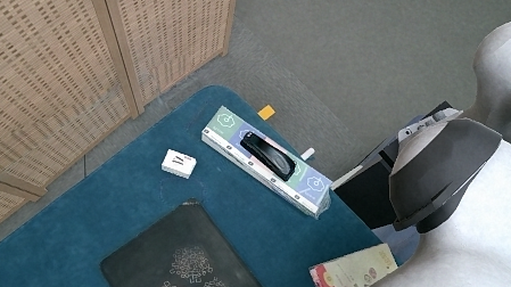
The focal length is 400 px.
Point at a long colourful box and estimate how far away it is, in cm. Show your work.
Pixel: (222, 132)
Edges: (209, 121), (329, 205)
Size in pixels = sqrt((329 - 209)^2 + (205 - 121)^2) = 146 px
Physical size: about 29.1 cm
Distance = focal length * physical size / size in pixels = 400 * 29.1 / 146 = 79.7 cm
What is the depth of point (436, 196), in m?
0.31
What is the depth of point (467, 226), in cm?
30.4
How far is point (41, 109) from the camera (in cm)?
113.6
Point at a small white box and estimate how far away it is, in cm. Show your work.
Pixel: (174, 160)
Edges: (165, 159), (193, 169)
Size in pixels = sqrt((193 - 165)^2 + (169 - 159)^2) = 30 px
Physical size: about 6.1 cm
Distance = focal length * physical size / size in pixels = 400 * 6.1 / 30 = 81.3 cm
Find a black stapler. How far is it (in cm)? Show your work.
Pixel: (258, 148)
Edges: (243, 136), (293, 173)
Size in pixels = sqrt((293 - 243)^2 + (173 - 136)^2) = 62 px
Physical size: about 11.8 cm
Distance = focal length * physical size / size in pixels = 400 * 11.8 / 62 = 76.1 cm
